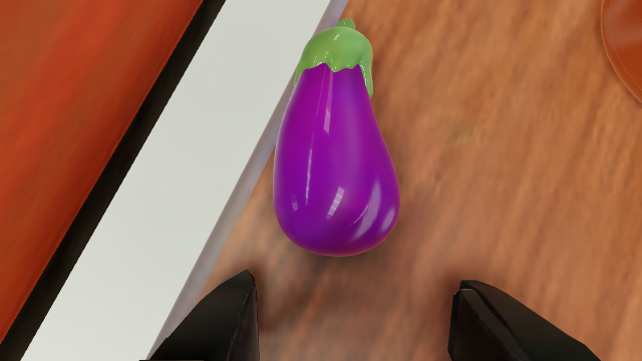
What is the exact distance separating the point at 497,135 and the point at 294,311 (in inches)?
3.54

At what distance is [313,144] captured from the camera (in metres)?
0.09

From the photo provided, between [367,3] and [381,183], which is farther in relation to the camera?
[367,3]

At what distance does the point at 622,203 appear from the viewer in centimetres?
11.4

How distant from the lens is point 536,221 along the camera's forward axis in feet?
0.37

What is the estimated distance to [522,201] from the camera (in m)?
0.11

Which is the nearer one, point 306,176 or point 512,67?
point 306,176

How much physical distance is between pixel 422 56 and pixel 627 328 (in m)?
0.11

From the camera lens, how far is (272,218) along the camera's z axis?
4.39 inches

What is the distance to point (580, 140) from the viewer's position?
11.7 centimetres

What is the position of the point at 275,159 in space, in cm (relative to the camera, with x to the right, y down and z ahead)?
(-1.4, -0.6, 10.5)

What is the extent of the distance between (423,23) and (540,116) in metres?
0.05

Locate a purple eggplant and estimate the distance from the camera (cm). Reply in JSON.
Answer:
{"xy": [346, 144], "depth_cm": 9.4}

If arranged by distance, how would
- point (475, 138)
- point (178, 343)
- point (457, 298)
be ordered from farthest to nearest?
point (475, 138) > point (457, 298) > point (178, 343)

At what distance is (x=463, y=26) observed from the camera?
124 millimetres

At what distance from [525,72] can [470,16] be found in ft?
0.09

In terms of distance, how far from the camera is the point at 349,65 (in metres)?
0.11

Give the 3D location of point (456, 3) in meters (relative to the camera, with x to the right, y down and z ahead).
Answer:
(0.050, -0.065, 0.125)
